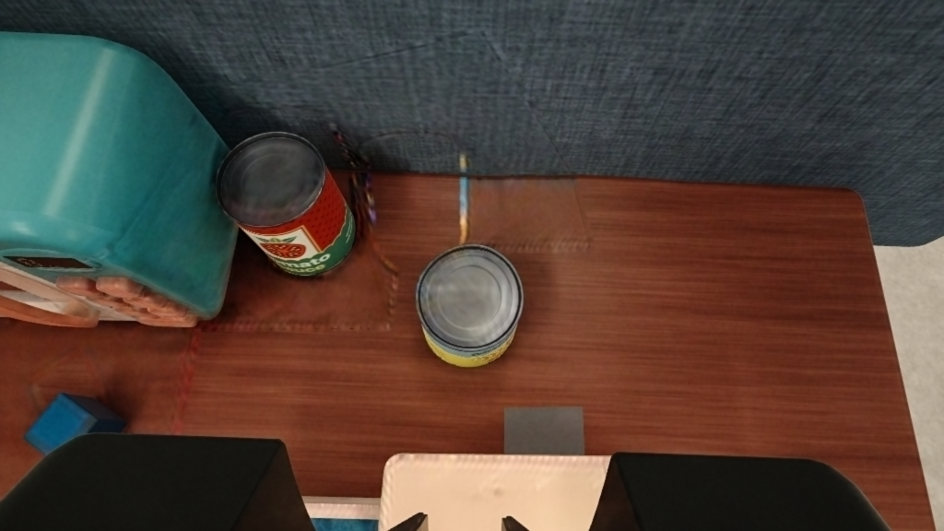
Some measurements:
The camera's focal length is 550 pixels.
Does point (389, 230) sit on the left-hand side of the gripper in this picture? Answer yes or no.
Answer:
Yes.
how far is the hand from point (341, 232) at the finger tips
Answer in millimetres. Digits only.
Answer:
250
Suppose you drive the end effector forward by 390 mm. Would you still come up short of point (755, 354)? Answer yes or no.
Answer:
No.
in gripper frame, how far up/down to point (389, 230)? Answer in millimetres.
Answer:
down by 18
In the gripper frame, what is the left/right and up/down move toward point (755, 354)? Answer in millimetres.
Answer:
right by 184; down by 81
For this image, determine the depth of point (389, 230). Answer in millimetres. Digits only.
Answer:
396
